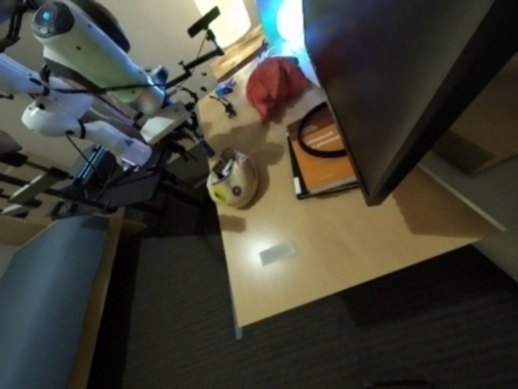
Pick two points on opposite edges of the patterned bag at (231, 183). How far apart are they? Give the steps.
Real size: about 17.1 cm
Endpoints: (221, 204), (245, 155)
Size in the image = sqrt((245 - 221)^2 + (204 - 155)^2) = 55 px
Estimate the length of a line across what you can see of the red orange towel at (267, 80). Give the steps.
Real size: about 17.5 cm
Endpoints: (256, 67), (284, 99)
Size in the image = sqrt((284 - 256)^2 + (99 - 67)^2) = 43 px
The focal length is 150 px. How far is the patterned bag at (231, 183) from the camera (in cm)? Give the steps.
Distance = focal length * real size / size in the image = 150 * 17.1 / 55 = 46.6 cm
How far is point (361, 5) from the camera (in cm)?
15.4
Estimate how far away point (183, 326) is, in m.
1.203
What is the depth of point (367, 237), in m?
0.339
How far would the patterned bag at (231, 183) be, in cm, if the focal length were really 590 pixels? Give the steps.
Distance = focal length * real size / size in the image = 590 * 17.1 / 55 = 183.4 cm
